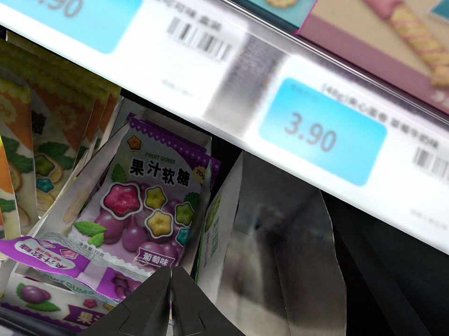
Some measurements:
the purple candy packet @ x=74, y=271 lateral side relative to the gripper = Left.
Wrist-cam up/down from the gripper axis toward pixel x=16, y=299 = Down.
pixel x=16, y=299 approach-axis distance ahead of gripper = 2in.
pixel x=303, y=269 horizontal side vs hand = Right.
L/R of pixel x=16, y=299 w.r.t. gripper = Left.
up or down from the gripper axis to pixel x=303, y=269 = Down.
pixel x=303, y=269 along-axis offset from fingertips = 6in.
